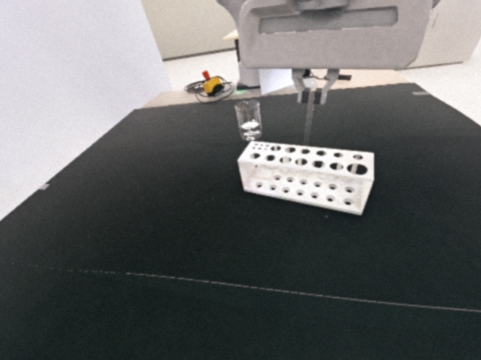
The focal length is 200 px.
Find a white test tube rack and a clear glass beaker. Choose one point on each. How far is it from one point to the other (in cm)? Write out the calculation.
White test tube rack: pixel (271, 171), depth: about 46.2 cm
Clear glass beaker: pixel (252, 117), depth: about 55.8 cm
Offset in the image plane: about 15.7 cm
Depth offset = 55.8 - 46.2 = 9.6 cm
Straight-line distance = sqrt(offset in the image plane^2 + depth offset^2) = sqrt(15.7^2 + 9.6^2) = 18.4 cm
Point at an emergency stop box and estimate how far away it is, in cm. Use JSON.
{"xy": [208, 86], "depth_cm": 91.4}
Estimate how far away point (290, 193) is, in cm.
41.3
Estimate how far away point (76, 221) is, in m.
0.466
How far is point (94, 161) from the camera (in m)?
0.669
